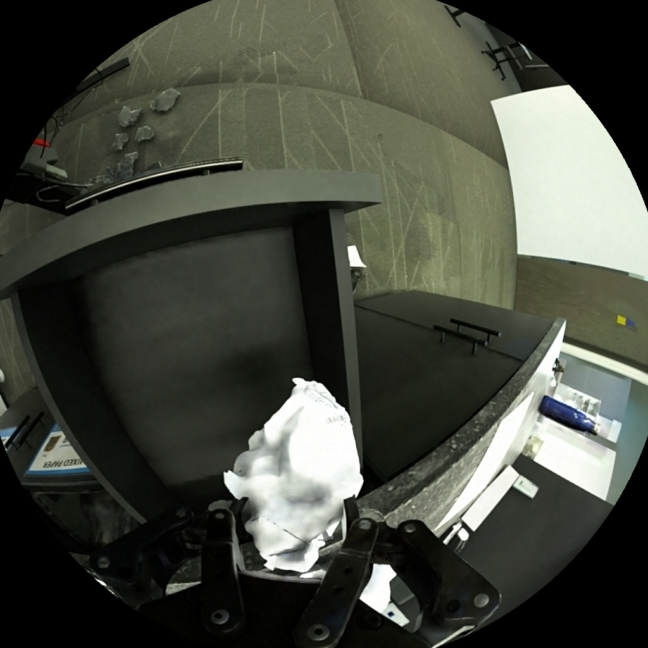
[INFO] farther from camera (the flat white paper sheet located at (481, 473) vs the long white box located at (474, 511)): the long white box
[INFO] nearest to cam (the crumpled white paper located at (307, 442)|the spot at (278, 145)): the crumpled white paper located at (307, 442)
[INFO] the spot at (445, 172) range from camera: 124.5 cm
